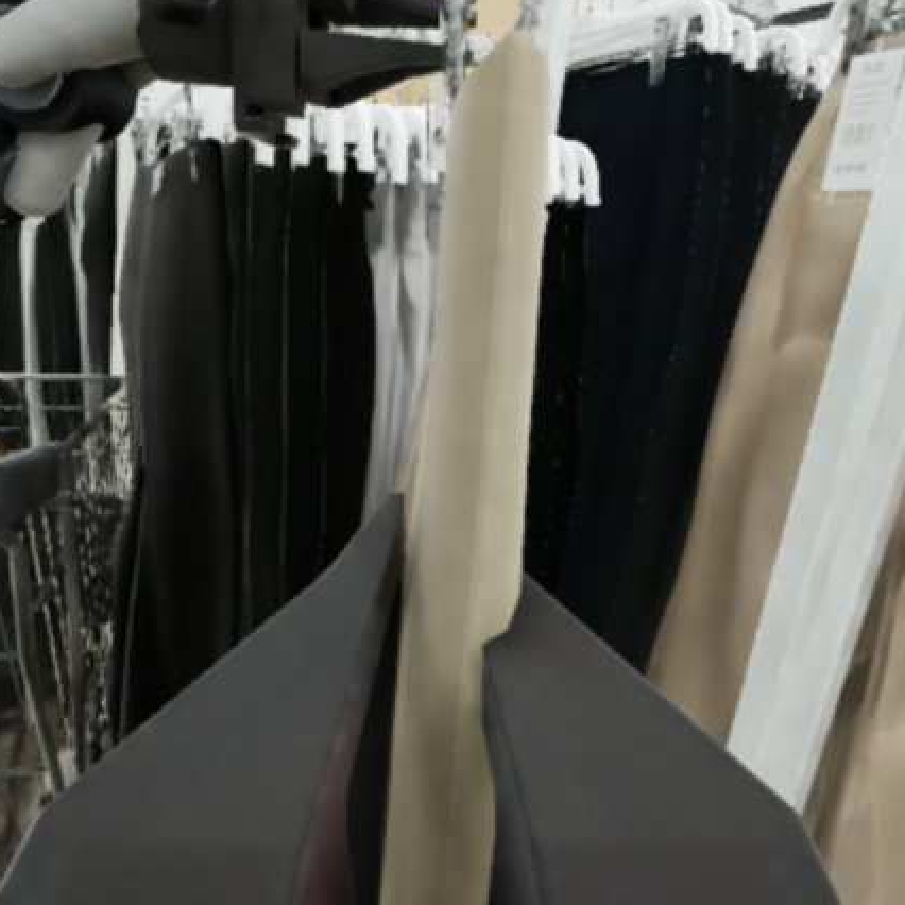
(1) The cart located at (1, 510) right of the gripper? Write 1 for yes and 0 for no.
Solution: 0
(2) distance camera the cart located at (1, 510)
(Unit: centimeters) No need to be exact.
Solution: The camera is 27 centimeters from the cart located at (1, 510).
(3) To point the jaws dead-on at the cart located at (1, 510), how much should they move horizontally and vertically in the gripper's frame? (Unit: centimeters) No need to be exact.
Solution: The sideways and vertical offset from the gripper's axis to the cart located at (1, 510) is 19 centimeters to the left and 10 centimeters down.
